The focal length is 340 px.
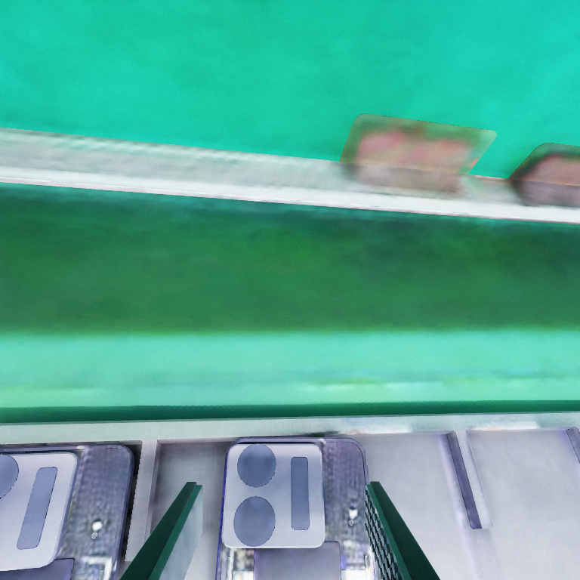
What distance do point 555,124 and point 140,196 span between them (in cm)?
41.7

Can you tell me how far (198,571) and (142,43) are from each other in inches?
13.50

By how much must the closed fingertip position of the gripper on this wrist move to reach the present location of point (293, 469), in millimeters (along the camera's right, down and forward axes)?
(5, -2, 17)

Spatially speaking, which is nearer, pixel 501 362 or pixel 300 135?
pixel 501 362

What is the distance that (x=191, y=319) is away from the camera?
0.253m

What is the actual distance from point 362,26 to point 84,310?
29.5cm

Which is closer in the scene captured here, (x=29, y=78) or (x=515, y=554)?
(x=515, y=554)

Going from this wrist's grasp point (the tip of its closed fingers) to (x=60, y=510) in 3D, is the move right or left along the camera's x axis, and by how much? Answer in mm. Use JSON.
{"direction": "left", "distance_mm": 103}

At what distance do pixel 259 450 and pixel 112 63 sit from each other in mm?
304

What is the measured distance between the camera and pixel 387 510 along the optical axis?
0.131 meters

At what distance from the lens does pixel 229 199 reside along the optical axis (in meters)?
0.320

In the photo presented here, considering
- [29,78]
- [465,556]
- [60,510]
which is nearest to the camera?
[60,510]

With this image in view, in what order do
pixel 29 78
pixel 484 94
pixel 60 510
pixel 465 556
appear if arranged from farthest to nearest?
1. pixel 484 94
2. pixel 29 78
3. pixel 465 556
4. pixel 60 510

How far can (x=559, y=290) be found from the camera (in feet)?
1.110

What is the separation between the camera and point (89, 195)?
29.2 centimetres

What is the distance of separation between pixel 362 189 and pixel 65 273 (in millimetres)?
276

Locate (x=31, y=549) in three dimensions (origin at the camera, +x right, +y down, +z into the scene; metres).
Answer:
(-0.113, 0.114, 0.150)

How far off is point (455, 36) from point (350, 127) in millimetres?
105

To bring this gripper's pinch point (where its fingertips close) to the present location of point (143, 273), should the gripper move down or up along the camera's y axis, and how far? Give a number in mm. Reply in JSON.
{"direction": "up", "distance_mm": 108}

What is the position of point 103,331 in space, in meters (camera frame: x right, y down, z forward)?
(-0.128, 0.029, 0.236)

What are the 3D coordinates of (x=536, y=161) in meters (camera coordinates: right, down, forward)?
(0.281, -0.147, 0.391)

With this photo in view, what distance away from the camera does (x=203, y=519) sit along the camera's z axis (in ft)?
0.581

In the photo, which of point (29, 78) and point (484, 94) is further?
point (484, 94)

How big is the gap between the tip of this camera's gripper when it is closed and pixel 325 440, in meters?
0.038

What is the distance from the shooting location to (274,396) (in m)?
0.236

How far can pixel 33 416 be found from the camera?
0.204 meters

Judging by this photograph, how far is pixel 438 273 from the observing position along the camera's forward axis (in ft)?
1.052
